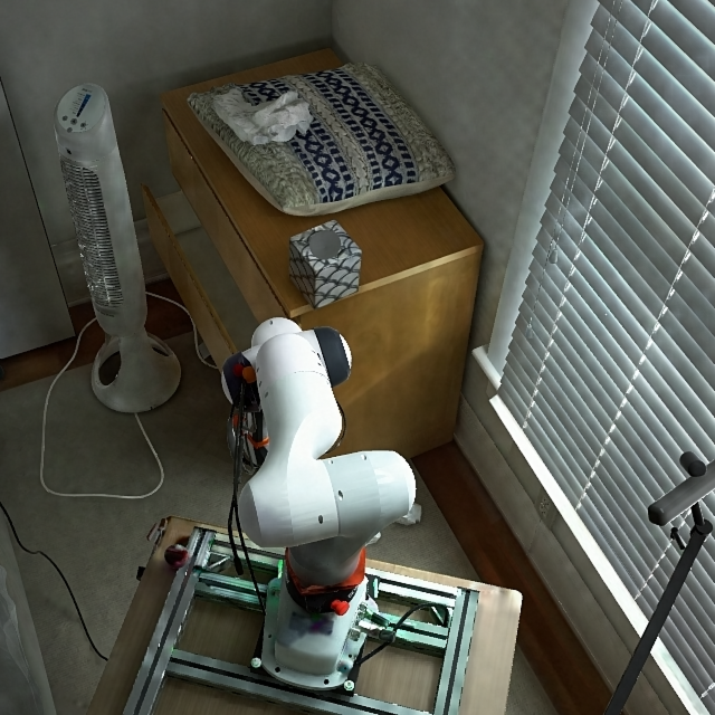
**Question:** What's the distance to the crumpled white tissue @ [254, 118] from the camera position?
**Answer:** 2.24 metres.

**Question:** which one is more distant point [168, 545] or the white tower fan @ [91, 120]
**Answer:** The white tower fan @ [91, 120].

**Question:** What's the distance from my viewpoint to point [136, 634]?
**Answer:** 1.71 metres.

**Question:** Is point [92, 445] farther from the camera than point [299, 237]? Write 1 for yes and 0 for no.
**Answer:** 1

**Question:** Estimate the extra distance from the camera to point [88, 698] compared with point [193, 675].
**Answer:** 0.76 metres.

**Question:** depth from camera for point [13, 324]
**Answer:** 2.92 metres.

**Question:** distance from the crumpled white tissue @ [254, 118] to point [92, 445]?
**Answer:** 1.09 metres.

